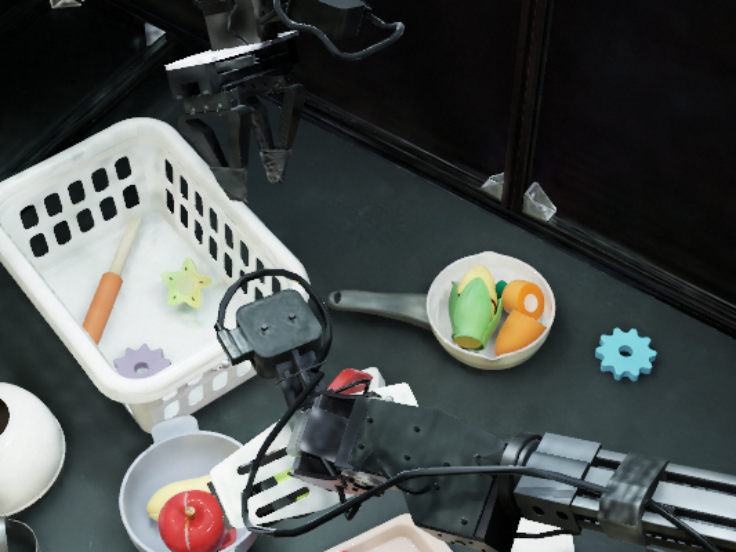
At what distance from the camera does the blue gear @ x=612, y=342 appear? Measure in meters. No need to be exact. 1.3 metres
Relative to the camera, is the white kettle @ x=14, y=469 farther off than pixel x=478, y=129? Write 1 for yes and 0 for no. 0
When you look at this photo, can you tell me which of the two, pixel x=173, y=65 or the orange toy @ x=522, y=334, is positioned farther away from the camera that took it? The orange toy @ x=522, y=334
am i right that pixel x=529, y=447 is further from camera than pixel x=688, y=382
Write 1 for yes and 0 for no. 0
